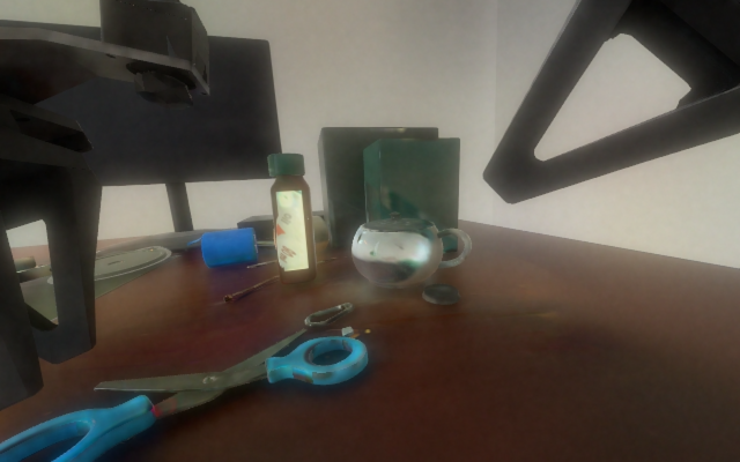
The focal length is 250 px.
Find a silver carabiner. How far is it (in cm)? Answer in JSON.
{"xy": [345, 305], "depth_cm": 19.9}
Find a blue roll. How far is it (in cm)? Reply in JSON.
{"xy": [237, 244], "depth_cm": 32.7}
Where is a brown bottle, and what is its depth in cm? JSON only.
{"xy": [286, 199], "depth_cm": 24.1}
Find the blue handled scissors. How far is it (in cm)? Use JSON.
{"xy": [133, 411], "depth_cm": 10.1}
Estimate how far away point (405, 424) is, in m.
0.100
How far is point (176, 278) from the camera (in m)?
0.302
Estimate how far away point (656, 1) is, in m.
0.068
